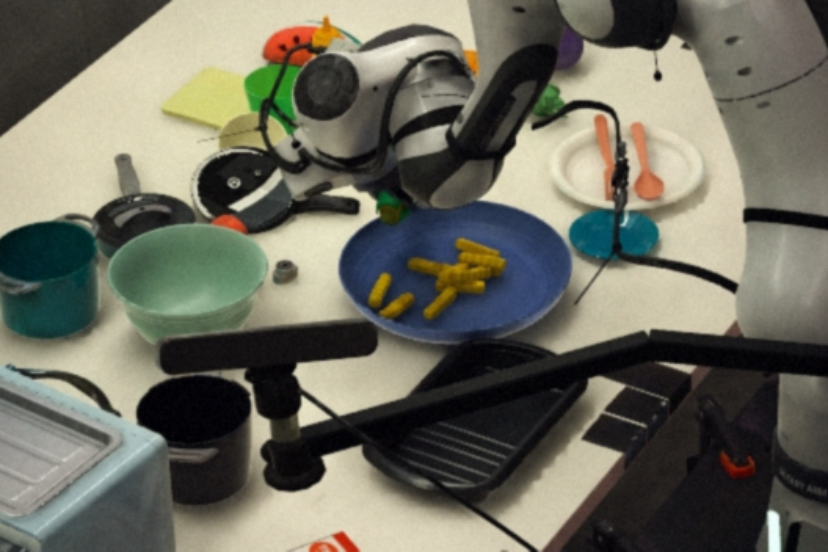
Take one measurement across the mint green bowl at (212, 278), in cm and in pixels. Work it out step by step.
True size ≈ 16.2 cm
Edges: (114, 293), (267, 265)
Apparent size = √((267 − 114)² + (293 − 265)²) = 156 px
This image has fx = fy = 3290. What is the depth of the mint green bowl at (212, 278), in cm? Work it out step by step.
Depth = focal length × true size / apparent size = 3290 × 16.2 / 156 = 341.7 cm
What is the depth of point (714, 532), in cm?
324.1
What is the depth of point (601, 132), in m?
3.75
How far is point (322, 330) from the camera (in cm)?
260.3
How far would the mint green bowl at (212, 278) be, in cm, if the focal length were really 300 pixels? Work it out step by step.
Depth = focal length × true size / apparent size = 300 × 16.2 / 156 = 31.2 cm
